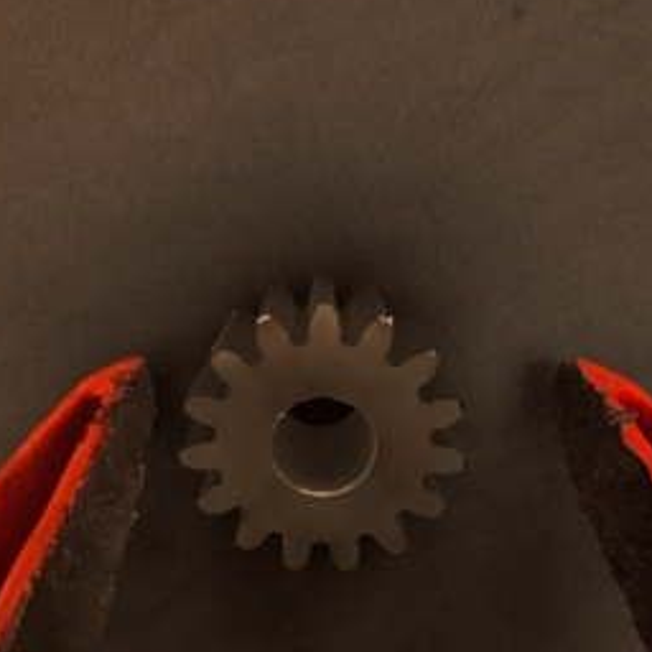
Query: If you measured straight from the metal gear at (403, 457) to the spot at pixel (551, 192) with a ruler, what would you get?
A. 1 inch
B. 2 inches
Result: B
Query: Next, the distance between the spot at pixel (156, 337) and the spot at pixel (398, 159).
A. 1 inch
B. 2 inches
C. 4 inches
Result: B
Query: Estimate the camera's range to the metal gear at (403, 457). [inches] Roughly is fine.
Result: 4 inches
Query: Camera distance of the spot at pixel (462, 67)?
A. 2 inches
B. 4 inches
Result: B
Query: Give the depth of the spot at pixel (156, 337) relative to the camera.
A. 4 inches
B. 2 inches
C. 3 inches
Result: A
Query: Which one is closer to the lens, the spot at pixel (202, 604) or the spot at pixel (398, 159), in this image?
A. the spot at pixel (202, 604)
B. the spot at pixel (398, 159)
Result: B
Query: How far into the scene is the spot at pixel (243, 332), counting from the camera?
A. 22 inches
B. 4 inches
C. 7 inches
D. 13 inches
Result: B
